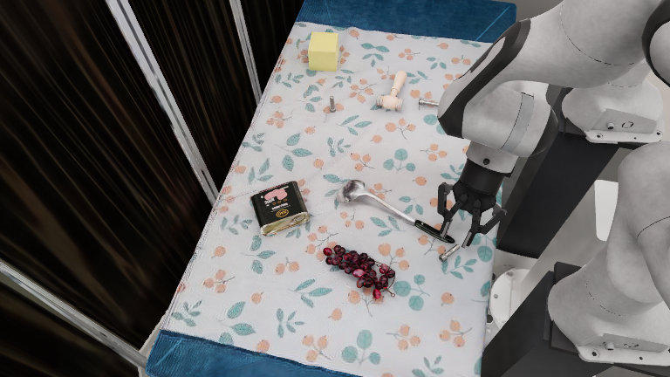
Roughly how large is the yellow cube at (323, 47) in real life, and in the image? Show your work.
Physical size ≈ 9.5 cm
Opposite edges: (323, 32), (323, 70)
Apparent size = 70 - 32 = 38 px
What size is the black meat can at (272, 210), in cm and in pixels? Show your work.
Physical size ≈ 10.5 cm
Opposite edges: (255, 216), (303, 200)
Apparent size = √((303 - 255)² + (216 - 200)²) = 51 px
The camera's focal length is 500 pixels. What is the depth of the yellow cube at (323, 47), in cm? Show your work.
Depth = focal length × physical size / apparent size = 500 × 9.5 / 38 = 125.0 cm
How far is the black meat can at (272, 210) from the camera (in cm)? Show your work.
Depth = focal length × physical size / apparent size = 500 × 10.5 / 51 = 102.9 cm
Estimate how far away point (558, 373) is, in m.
1.065
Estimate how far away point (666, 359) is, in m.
0.872
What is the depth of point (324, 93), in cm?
126.0
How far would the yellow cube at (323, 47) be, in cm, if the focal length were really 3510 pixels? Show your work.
Depth = focal length × physical size / apparent size = 3510 × 9.5 / 38 = 877.5 cm
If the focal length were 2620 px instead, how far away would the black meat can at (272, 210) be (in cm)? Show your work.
Depth = focal length × physical size / apparent size = 2620 × 10.5 / 51 = 539.4 cm
